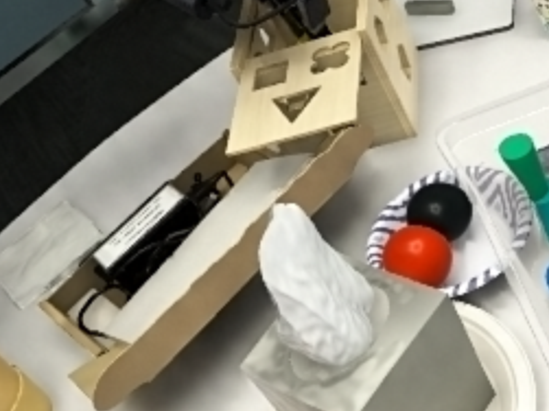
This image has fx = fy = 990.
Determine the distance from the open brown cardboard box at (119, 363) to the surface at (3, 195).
2.085 m

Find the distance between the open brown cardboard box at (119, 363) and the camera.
0.789 m

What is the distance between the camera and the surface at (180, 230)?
0.995 m

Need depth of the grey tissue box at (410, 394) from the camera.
0.670 m

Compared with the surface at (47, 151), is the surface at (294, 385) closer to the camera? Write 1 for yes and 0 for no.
1

